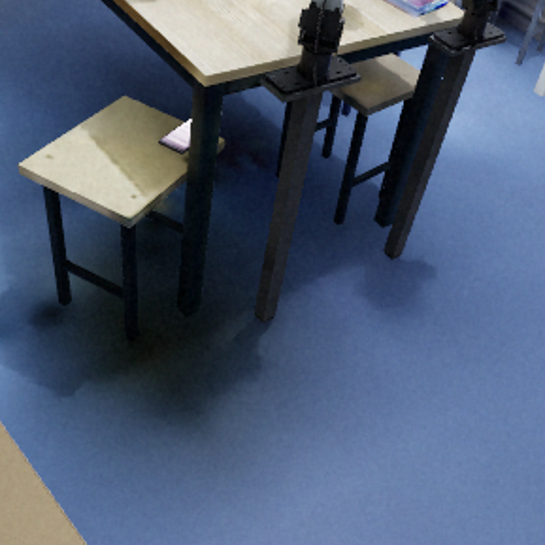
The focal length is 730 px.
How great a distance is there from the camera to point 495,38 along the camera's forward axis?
1.770m

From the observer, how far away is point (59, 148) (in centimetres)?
172.6

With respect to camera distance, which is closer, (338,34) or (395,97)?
(338,34)

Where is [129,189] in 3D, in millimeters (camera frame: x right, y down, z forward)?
(-317, -186, 1649)

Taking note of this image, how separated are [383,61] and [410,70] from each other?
87 millimetres

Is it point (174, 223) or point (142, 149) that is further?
point (174, 223)

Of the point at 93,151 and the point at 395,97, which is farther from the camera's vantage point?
the point at 395,97

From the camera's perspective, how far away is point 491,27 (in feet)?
5.894

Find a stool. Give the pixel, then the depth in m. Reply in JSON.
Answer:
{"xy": [93, 166], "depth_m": 1.691}

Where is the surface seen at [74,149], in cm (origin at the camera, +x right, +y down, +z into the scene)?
(-45.7, -28.5, 172.7)

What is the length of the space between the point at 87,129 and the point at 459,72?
0.924 m

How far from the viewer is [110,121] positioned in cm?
182.2

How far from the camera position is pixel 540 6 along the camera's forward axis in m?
3.100

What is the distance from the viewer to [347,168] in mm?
2207

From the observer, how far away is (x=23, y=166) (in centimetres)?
166.4

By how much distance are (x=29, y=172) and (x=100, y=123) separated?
9.40 inches

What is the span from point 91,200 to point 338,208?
931 mm

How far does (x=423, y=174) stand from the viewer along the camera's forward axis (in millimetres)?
2030
